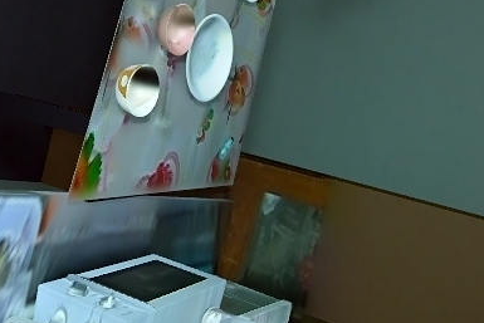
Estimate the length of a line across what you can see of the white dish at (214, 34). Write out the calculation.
Real span ≈ 20.8 cm
Opposite edges: (209, 15), (209, 100)
Apparent span = 100 - 15 = 85 px
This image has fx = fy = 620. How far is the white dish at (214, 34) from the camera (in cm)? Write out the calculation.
Distance from the camera = focal length × real span / apparent span = 620 × 20.8 / 85 = 151.7 cm
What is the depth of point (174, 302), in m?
1.274
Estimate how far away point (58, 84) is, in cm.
221.6
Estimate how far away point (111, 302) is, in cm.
118.4
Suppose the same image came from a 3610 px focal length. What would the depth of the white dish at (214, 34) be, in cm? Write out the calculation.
Distance from the camera = focal length × real span / apparent span = 3610 × 20.8 / 85 = 883.4 cm
